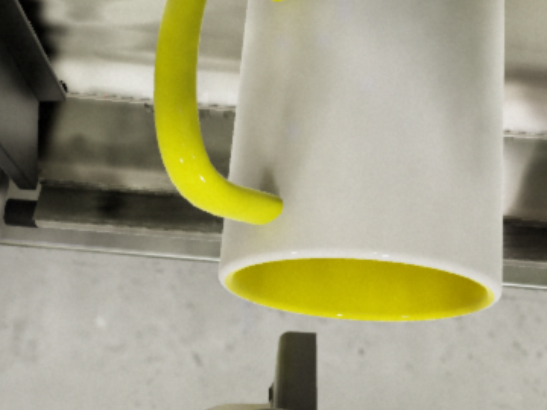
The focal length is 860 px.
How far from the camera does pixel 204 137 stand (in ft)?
1.262

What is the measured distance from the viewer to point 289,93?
0.234 meters

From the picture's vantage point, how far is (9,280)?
0.446 m

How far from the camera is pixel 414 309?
0.918ft

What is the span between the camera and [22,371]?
0.433 meters

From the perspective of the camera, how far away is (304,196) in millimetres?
221

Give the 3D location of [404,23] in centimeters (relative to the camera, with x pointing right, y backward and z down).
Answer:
(3.6, -23.2, -4.9)

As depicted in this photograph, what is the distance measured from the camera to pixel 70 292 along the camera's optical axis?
1.461 ft

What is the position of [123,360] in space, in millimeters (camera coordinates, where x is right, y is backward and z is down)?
(-75, -436, 79)

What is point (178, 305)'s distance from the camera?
0.445m

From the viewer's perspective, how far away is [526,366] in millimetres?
440
